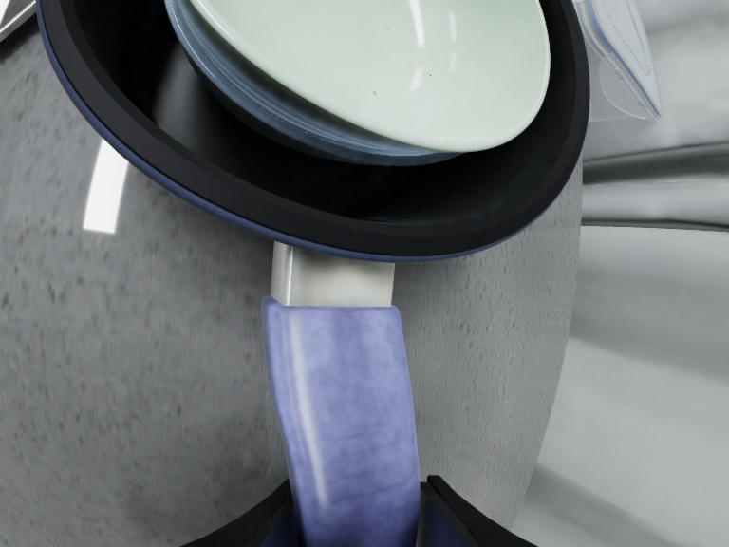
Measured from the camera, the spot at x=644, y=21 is 19.5 centimeters away.
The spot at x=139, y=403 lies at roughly 11.4 centimeters from the camera.
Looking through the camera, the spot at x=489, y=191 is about 10.0 centimeters away.
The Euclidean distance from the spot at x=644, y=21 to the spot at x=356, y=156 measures 36.7 centimeters.
